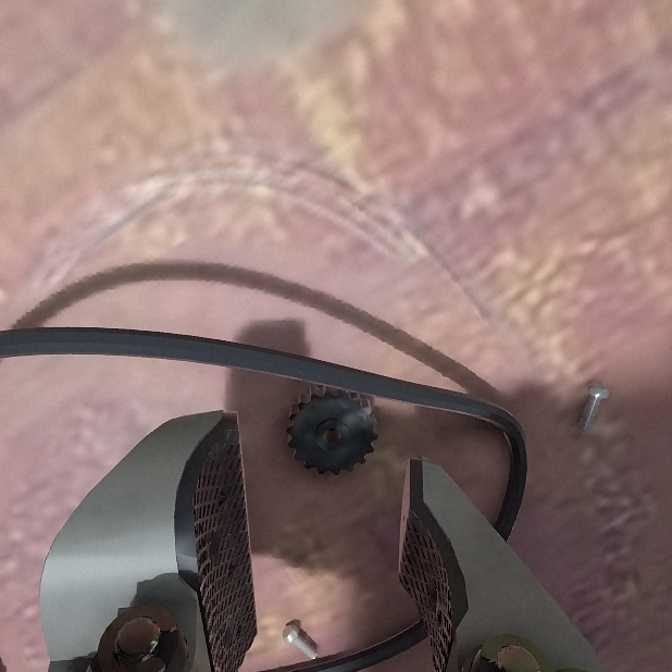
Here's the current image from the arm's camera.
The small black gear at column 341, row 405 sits 128 mm from the camera.
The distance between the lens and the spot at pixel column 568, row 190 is 125 mm.
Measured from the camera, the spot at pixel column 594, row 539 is 147 mm away.
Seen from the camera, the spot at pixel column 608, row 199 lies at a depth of 125 mm.
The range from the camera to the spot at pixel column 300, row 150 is 120 mm.
